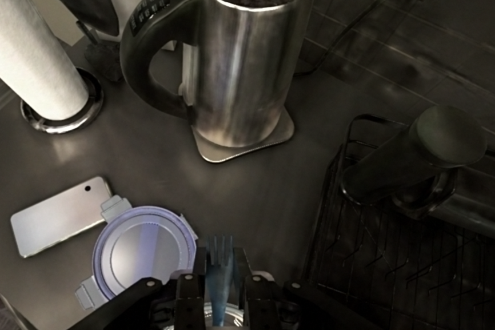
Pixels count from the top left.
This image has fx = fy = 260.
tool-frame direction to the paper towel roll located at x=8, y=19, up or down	up
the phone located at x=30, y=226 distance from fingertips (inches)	13.3
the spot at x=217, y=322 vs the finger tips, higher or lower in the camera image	lower
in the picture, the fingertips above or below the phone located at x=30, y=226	below
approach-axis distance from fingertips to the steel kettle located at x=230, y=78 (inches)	5.3
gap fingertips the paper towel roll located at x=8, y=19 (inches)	13.4
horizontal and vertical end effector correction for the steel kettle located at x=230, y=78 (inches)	right: 0.6 and up: 5.6
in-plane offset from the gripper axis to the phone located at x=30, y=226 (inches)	left: 10.6 and down: 2.0
